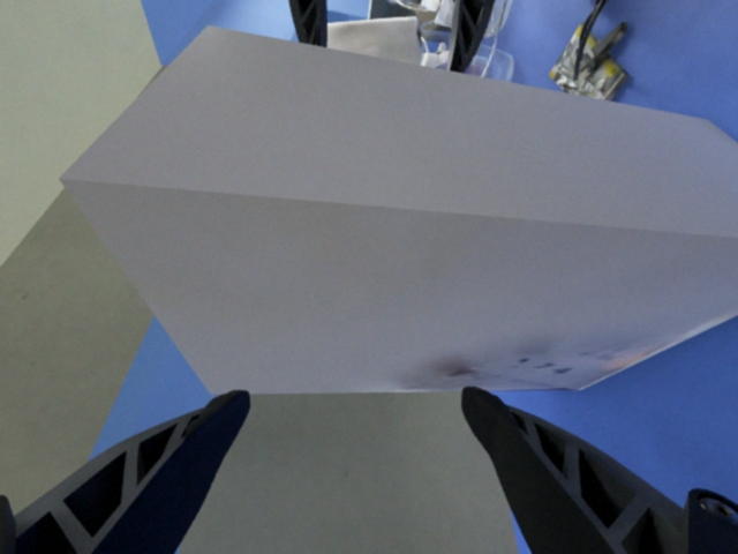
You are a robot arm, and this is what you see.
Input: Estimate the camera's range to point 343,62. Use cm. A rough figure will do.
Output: 16 centimetres.
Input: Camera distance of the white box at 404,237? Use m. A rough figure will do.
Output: 0.11 metres.
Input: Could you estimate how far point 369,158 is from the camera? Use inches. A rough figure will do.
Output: 4 inches.
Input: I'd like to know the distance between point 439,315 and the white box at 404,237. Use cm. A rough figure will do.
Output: 6 centimetres.
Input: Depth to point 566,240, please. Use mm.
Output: 116 millimetres.
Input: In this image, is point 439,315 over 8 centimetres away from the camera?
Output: Yep.
